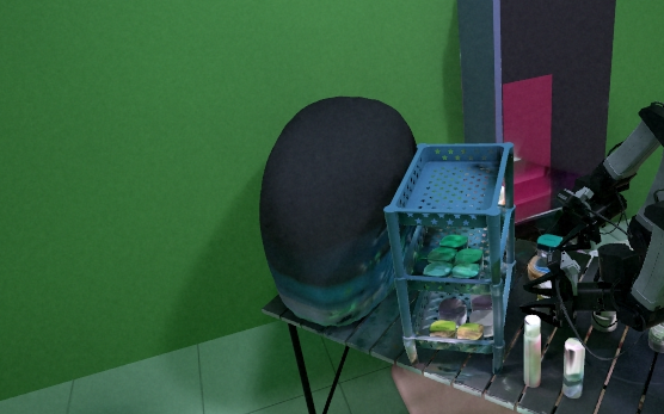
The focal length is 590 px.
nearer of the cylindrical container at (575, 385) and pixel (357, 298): the cylindrical container at (575, 385)
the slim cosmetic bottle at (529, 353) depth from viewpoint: 1.06 m
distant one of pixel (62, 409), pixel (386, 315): pixel (62, 409)
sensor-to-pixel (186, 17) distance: 1.69 m
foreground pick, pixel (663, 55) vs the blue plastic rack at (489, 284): the blue plastic rack at (489, 284)
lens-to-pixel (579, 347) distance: 1.00 m
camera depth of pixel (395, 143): 1.40 m
